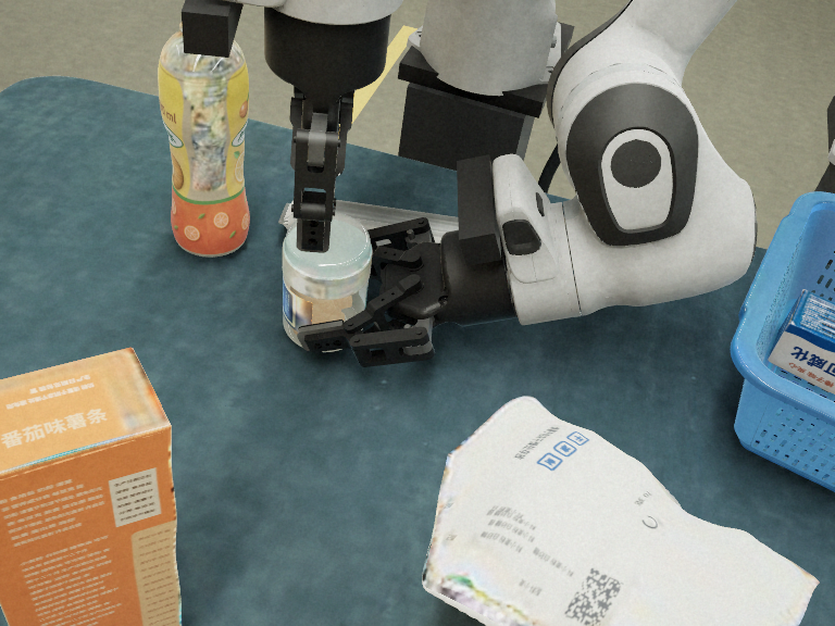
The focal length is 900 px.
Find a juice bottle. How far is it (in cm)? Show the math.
Pixel: (200, 222)
Endpoints: (169, 140), (244, 139)
Apparent span = √((244 - 169)² + (140 - 139)²) = 75 px
True span ≈ 5.8 cm
Distance from the camera = focal length · true span / apparent span = 900 · 5.8 / 75 = 69.6 cm
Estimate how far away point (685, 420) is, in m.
0.72
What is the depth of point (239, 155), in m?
0.74
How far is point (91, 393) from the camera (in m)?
0.39
